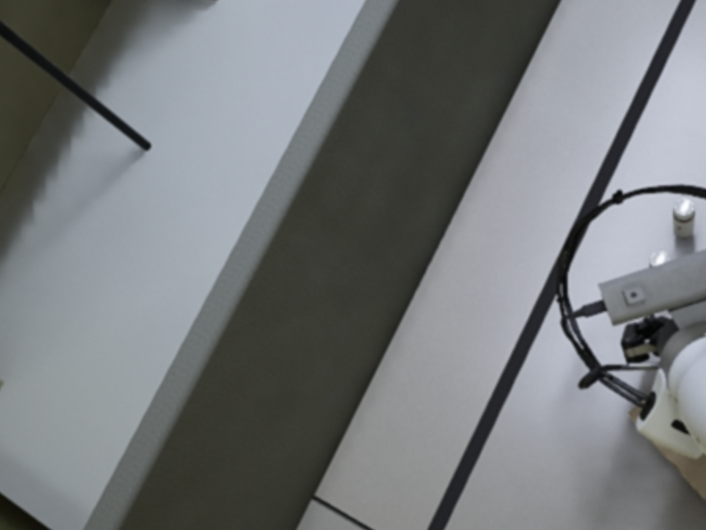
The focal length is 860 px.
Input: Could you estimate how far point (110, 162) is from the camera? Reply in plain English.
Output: Roughly 1438 mm.
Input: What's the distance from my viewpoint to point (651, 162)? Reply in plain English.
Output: Looks like 1127 mm.
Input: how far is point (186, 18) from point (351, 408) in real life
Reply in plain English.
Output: It comes to 758 mm.
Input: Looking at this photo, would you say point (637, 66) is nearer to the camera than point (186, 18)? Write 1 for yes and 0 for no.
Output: 1
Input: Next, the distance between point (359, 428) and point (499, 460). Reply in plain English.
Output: It's about 190 mm.
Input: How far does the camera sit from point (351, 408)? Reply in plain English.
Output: It's roughly 1152 mm from the lens.
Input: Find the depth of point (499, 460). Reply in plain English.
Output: Looks like 1071 mm.
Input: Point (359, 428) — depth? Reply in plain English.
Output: About 1145 mm.
